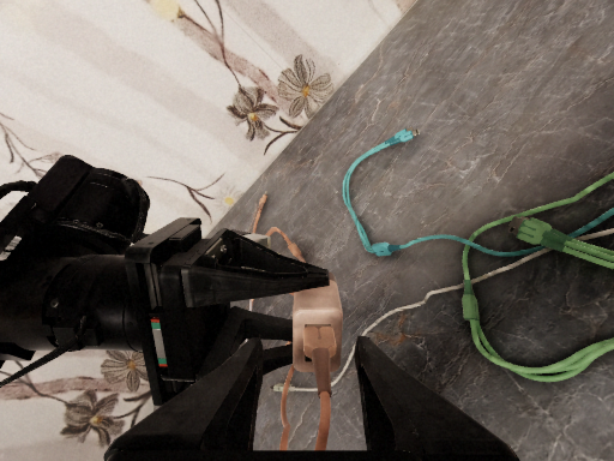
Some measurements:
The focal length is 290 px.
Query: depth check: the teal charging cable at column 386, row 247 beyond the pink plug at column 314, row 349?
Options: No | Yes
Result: Yes
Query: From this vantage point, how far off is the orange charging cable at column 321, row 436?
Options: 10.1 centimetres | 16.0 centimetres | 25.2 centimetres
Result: 10.1 centimetres
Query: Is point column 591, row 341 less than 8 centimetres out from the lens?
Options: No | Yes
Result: No
